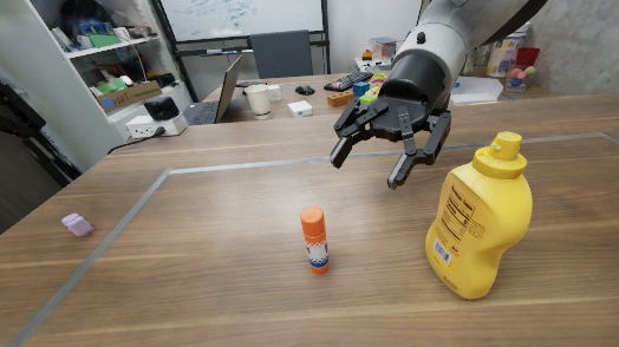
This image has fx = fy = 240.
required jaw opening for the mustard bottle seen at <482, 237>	83 millimeters
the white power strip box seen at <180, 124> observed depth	724 millimeters
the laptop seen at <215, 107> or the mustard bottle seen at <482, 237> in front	the mustard bottle
